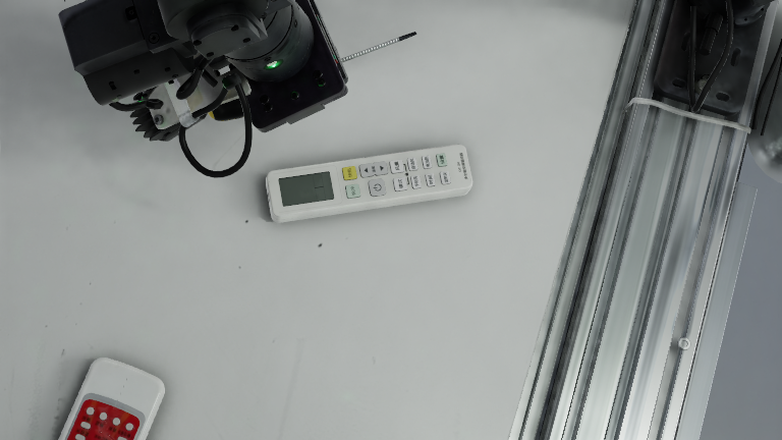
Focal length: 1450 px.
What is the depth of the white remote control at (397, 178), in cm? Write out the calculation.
Actual size: about 15.1 cm
Endpoints: (267, 197), (470, 168)
Apparent size = sqrt((470 - 267)^2 + (197 - 168)^2) = 205 px
Depth = focal length * actual size / apparent size = 1450 * 15.1 / 205 = 106.8 cm
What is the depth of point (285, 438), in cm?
102.2
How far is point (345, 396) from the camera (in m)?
1.03
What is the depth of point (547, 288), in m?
1.07
